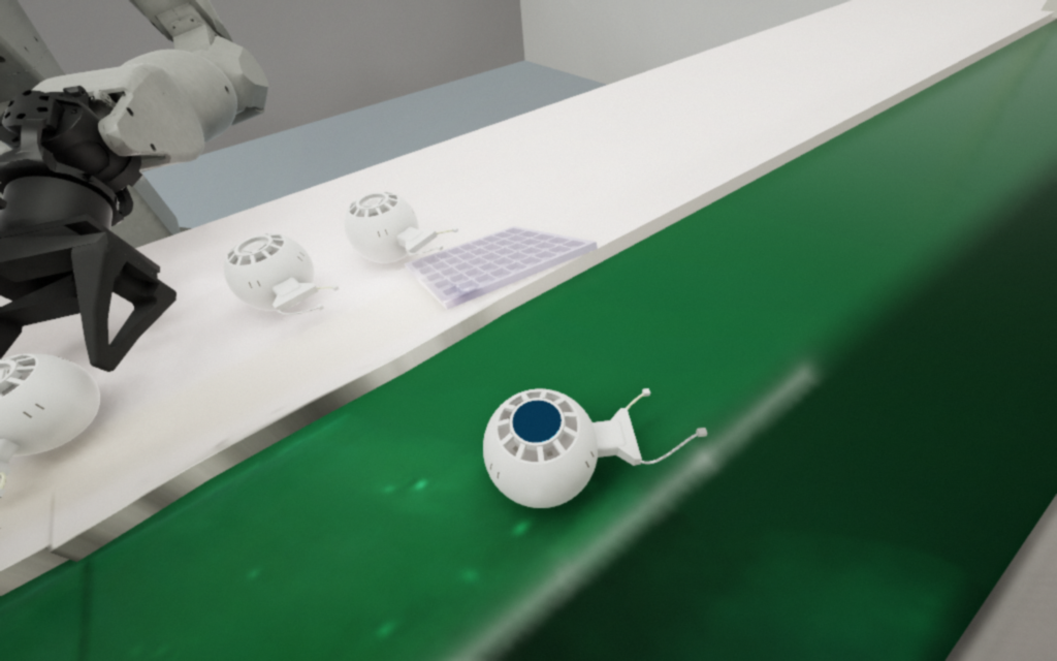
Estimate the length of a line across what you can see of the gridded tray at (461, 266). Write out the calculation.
Actual span ≈ 13.9 cm
Edges: (424, 287), (570, 236)
Apparent span = √((570 - 424)² + (287 - 236)²) = 155 px
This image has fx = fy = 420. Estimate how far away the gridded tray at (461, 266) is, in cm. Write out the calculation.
Distance from the camera = focal length × actual span / apparent span = 420 × 13.9 / 155 = 37.7 cm
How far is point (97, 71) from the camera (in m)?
0.406
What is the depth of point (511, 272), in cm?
35.9
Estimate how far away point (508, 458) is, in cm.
21.4
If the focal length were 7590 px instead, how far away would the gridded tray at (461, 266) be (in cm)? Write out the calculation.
Distance from the camera = focal length × actual span / apparent span = 7590 × 13.9 / 155 = 680.7 cm
